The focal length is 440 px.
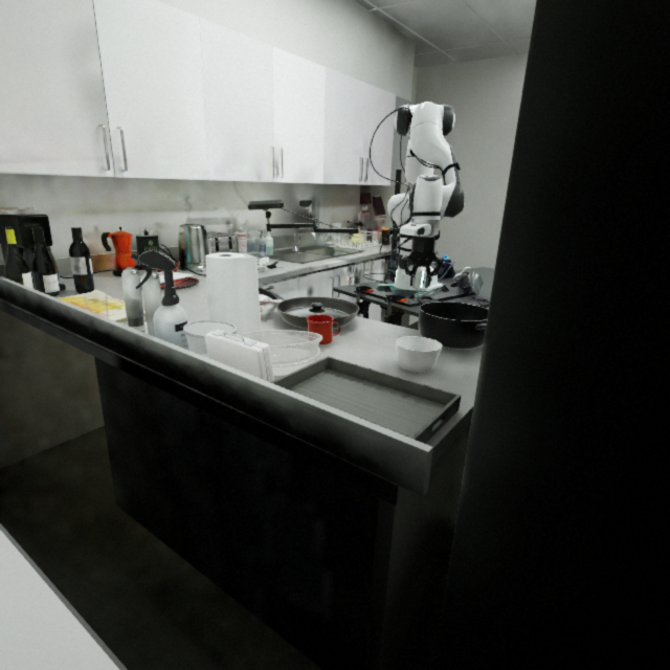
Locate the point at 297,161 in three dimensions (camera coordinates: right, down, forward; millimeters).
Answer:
(-259, -1209, 3058)

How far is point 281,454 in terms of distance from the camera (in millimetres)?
1226

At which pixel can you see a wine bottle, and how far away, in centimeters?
(12, 271), 173.7 centimeters

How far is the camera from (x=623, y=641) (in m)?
0.637

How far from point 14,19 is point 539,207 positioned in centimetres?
205.2

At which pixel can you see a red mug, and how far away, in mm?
(322, 324), 1383 mm

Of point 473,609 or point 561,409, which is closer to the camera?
point 561,409

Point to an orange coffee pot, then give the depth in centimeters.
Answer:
(123, 247), 226.8 centimeters

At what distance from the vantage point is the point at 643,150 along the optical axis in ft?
1.559

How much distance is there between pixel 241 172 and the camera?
2.655 meters

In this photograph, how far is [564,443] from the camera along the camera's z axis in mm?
603

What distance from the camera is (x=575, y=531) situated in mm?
630

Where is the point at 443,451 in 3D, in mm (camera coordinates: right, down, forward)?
(228, 245, 920)

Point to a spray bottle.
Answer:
(165, 318)

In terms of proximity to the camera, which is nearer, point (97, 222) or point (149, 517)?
point (149, 517)

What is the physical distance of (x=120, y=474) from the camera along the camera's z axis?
189.9 centimetres

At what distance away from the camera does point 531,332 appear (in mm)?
586

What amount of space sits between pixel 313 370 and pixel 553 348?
0.670m

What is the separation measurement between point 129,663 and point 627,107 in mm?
1808

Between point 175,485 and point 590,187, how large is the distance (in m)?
1.609

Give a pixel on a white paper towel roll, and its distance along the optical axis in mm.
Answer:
(239, 288), 1292 mm

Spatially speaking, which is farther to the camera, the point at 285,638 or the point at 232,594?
the point at 232,594
